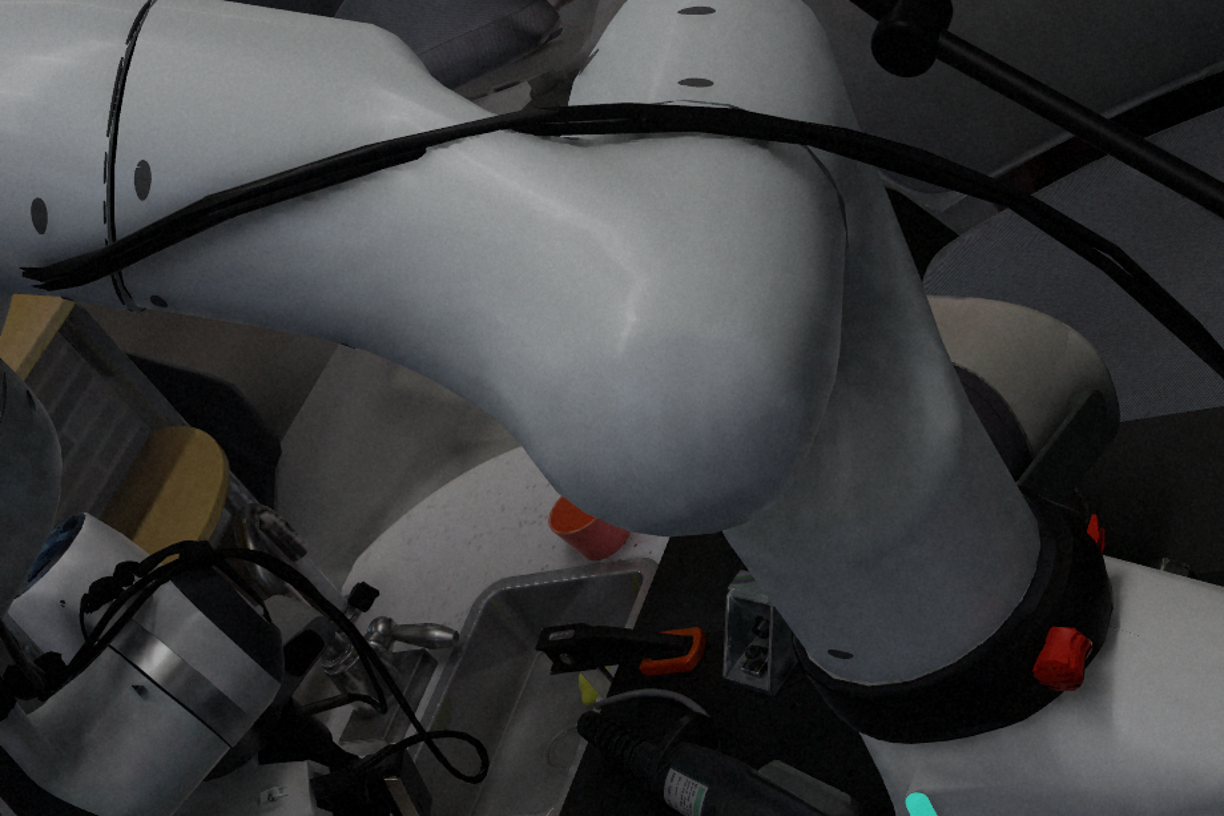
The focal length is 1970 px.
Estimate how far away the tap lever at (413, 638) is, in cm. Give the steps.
Actual size ≈ 7.3 cm
Edges: (367, 632), (457, 645)
Size in the image = √((457 - 367)² + (645 - 632)²) = 91 px
Depth = focal length × actual size / size in the image = 1970 × 7.3 / 91 = 158.0 cm
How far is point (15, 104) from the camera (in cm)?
64.7
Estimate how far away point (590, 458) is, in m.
0.621
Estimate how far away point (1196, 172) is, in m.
1.051
